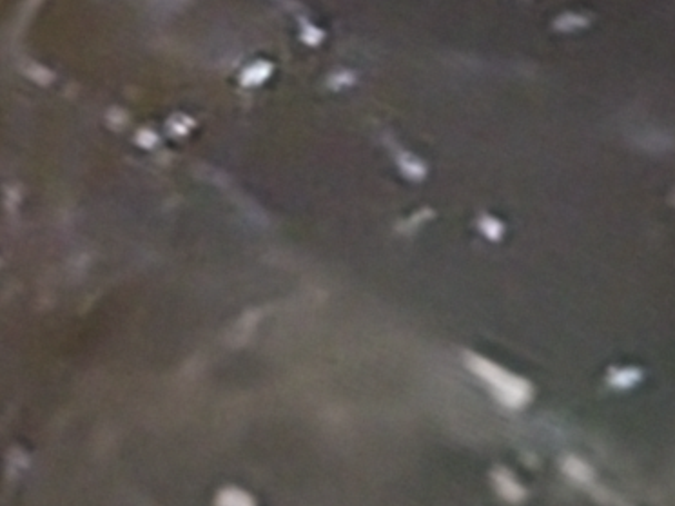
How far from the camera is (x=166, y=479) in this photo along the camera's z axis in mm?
322

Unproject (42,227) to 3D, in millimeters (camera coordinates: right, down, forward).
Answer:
(-49, -4, 335)

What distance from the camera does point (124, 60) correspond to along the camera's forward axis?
1.123ft

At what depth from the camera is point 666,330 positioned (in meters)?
0.324

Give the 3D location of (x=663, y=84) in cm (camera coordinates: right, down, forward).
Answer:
(5.5, -2.8, 33.6)

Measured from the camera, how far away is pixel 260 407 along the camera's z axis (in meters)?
0.325

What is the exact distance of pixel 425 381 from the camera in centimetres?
32.4

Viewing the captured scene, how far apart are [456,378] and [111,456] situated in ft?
0.187

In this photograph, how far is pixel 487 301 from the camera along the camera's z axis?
327 millimetres

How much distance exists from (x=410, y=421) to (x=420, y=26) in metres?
0.068

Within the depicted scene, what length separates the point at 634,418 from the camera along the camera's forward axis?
0.321m

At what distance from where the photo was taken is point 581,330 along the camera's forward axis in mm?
325

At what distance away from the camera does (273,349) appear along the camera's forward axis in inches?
12.88

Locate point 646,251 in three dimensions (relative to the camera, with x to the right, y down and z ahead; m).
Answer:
(0.051, 0.000, 0.328)
